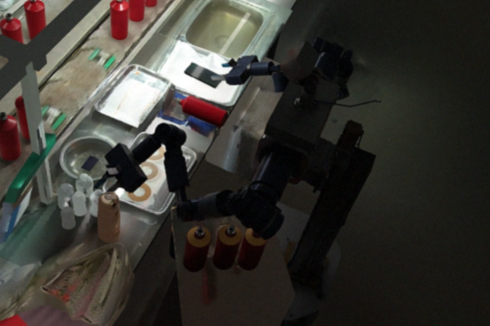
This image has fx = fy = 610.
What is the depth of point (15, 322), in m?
1.76
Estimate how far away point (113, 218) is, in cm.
200.2
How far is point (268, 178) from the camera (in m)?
1.83
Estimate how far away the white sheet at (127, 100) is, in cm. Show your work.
Real size: about 17.1 cm
Opposite edges: (112, 93), (149, 110)
Size in pixels = sqrt((149 - 112)^2 + (110 - 93)^2) = 41 px
Distance = focal length * real size / size in pixels = 610 * 17.1 / 41 = 254.4 cm
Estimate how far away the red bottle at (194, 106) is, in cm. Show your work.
Real size: about 22.0 cm
Opposite edges: (176, 99), (225, 120)
Size in pixels = sqrt((225 - 176)^2 + (120 - 99)^2) = 53 px
Distance = focal length * real size / size in pixels = 610 * 22.0 / 53 = 253.2 cm
